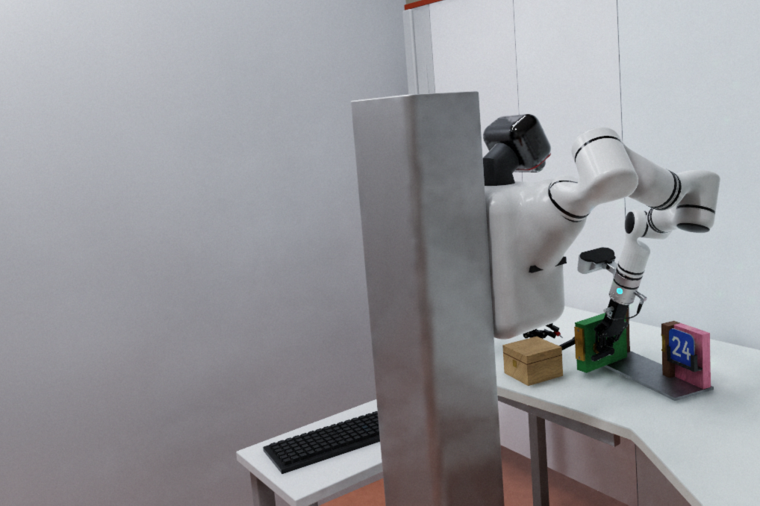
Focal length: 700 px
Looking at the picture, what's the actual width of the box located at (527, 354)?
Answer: 14 cm.
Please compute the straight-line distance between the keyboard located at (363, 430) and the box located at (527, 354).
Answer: 44 cm.
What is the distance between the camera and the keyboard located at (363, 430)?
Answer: 168 cm.
